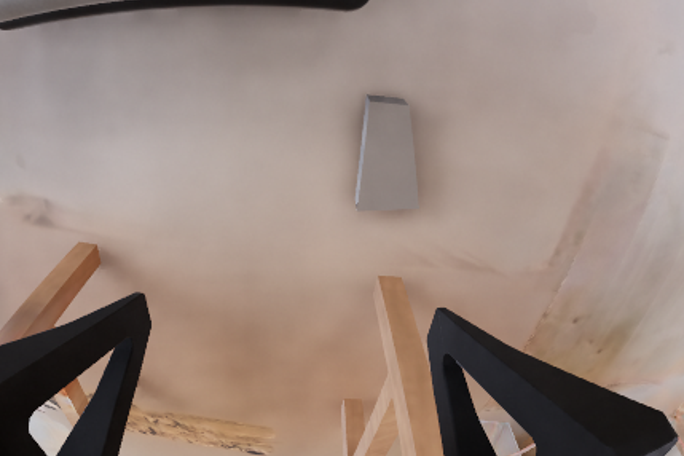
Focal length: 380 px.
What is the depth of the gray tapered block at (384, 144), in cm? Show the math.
True size ≈ 15.2 cm
Edge pixels: (382, 95), (387, 210)
Size in pixels = √((387 − 382)² + (210 − 95)²) = 115 px
Depth = focal length × true size ÷ size in pixels = 380 × 15.2 ÷ 115 = 50.2 cm
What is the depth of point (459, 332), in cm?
8.8
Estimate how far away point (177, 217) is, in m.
0.561
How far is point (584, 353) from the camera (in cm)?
68.9
